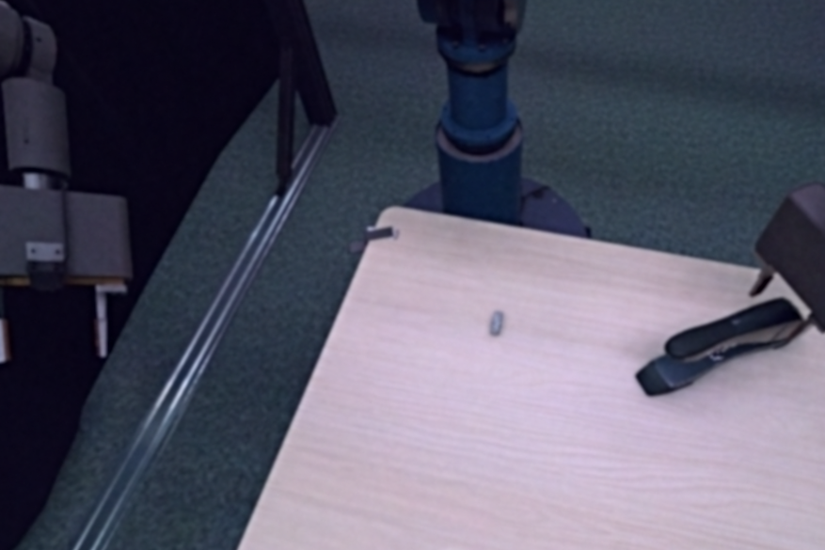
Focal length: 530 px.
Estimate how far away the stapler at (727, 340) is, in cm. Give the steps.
Actual span ≈ 22.5 cm
Edges: (635, 379), (801, 310)
Apparent span = √((801 − 635)² + (379 − 310)²) = 180 px
Depth = focal length × actual span / apparent span = 530 × 22.5 / 180 = 66.2 cm
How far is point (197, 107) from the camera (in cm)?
169.9
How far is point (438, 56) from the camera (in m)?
2.097
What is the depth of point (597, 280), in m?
0.788
